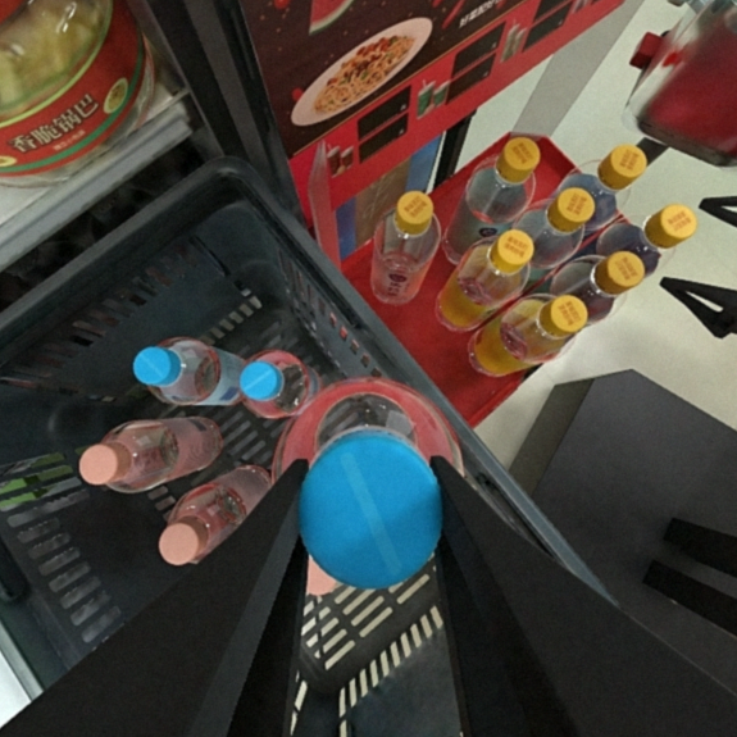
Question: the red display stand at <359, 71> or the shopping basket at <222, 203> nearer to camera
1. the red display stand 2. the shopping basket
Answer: 1

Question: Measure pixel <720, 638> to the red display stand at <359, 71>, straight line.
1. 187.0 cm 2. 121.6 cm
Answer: 2

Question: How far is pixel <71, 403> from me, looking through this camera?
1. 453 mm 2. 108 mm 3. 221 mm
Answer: 1

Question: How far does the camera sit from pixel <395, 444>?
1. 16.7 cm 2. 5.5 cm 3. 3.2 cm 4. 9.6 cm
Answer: 4

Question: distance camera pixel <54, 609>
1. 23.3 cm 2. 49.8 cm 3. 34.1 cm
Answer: 3

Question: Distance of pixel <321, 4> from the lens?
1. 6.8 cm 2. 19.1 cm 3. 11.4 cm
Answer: 2

